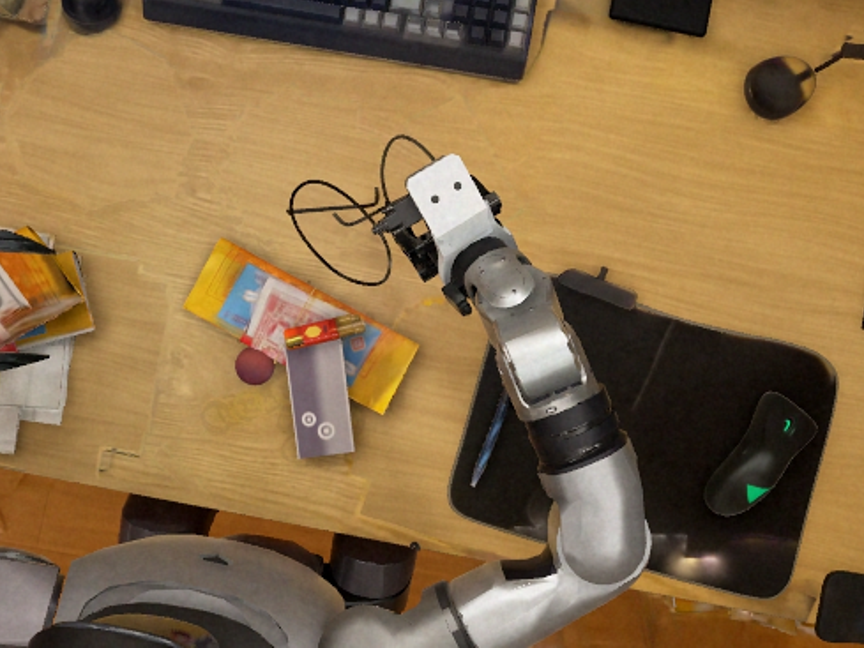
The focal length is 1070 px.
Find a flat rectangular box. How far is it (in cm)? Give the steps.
Position in the image: (322, 433)
Edge pixels: (313, 344), (326, 455)
Size in pixels = √((326 − 313)² + (455 − 344)²) = 112 px
True size ≈ 10.8 cm
Depth = focal length × true size ÷ size in pixels = 1070 × 10.8 ÷ 112 = 103.2 cm
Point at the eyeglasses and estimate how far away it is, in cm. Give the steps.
Position in the image: (338, 244)
Edge pixels: (295, 226), (385, 238)
Size in pixels = √((385 − 295)² + (238 − 226)²) = 91 px
True size ≈ 7.6 cm
Depth = focal length × true size ÷ size in pixels = 1070 × 7.6 ÷ 91 = 89.4 cm
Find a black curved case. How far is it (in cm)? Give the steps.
Position in the image: (762, 447)
Edge pixels: (725, 515), (795, 404)
Size in pixels = √((795 − 725)² + (515 − 404)²) = 131 px
True size ≈ 13.0 cm
Depth = focal length × true size ÷ size in pixels = 1070 × 13.0 ÷ 131 = 106.2 cm
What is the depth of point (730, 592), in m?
1.067
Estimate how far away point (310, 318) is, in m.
1.049
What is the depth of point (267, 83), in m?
1.075
